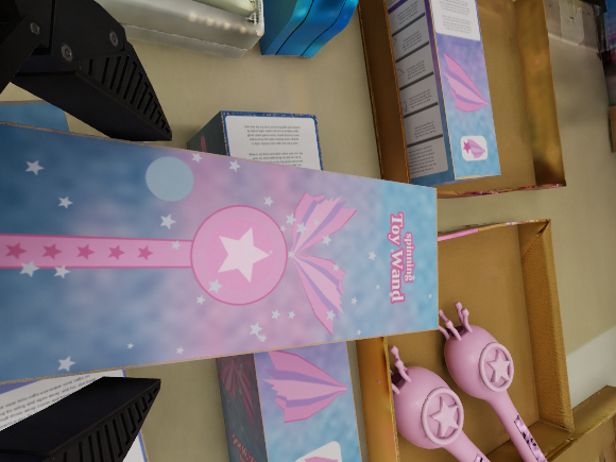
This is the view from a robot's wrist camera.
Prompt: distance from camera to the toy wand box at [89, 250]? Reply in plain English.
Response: Measured from the camera, the toy wand box at [89, 250] is 16 cm away.

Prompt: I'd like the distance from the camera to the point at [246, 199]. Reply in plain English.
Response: From the lens, the point at [246, 199] is about 20 cm away.

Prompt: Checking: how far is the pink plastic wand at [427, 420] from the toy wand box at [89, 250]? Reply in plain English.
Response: The estimated distance from the toy wand box at [89, 250] to the pink plastic wand at [427, 420] is 40 cm.

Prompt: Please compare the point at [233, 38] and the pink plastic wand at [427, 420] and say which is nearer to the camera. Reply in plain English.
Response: Looking at the point at [233, 38] and the pink plastic wand at [427, 420], the camera sits closer to the point at [233, 38].

